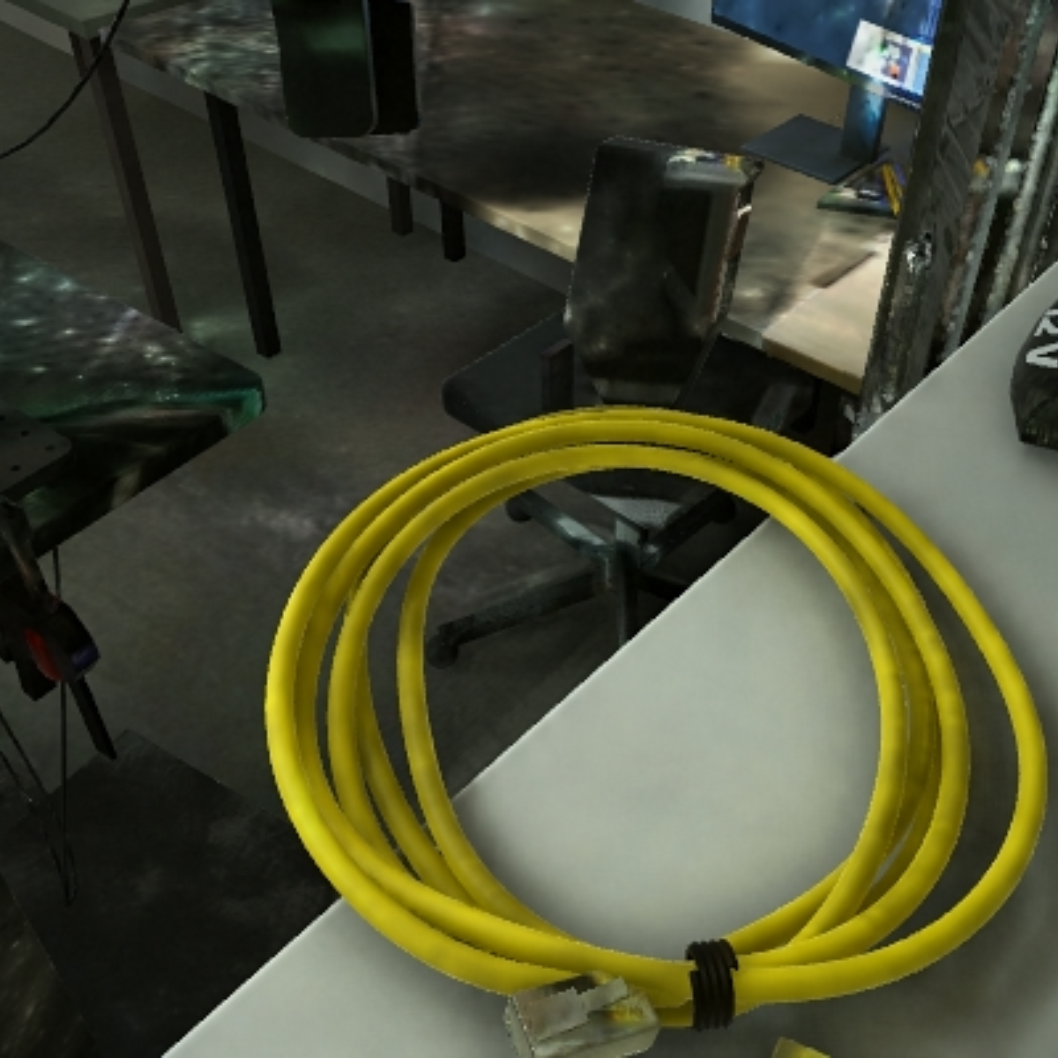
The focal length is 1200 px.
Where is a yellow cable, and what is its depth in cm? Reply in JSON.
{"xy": [588, 985], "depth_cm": 18.4}
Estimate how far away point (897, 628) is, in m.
0.260
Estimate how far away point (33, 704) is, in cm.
193.9
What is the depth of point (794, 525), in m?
0.276
